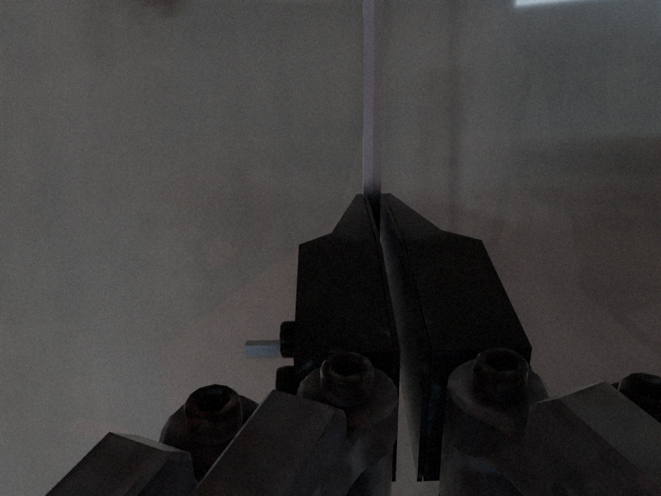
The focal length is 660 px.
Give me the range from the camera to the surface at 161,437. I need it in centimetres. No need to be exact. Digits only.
6
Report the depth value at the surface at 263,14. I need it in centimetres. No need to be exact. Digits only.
20
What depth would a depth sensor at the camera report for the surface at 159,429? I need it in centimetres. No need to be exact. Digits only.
25
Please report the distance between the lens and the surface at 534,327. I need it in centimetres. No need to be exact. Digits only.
18
